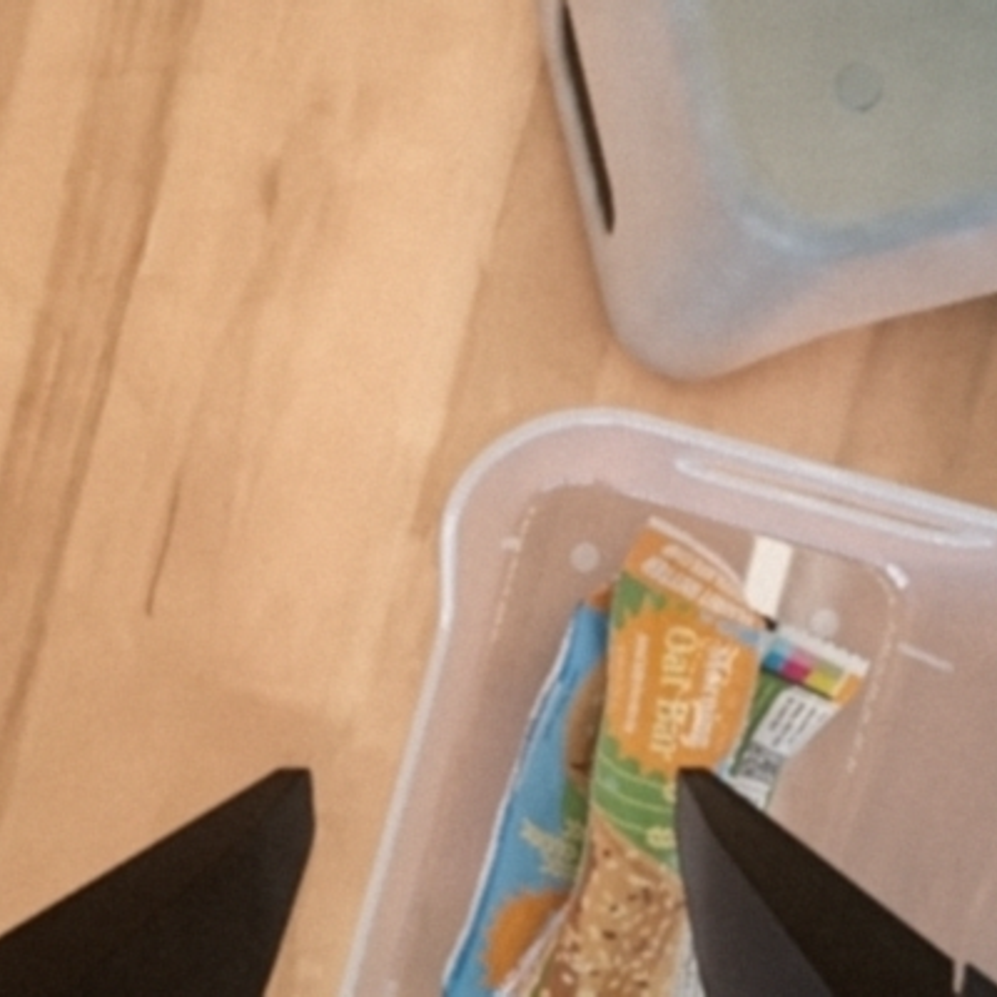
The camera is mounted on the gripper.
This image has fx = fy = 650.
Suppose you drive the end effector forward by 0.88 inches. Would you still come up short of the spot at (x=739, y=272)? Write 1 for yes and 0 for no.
1
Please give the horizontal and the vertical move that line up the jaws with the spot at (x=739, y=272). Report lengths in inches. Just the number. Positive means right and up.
+1.6, +2.7
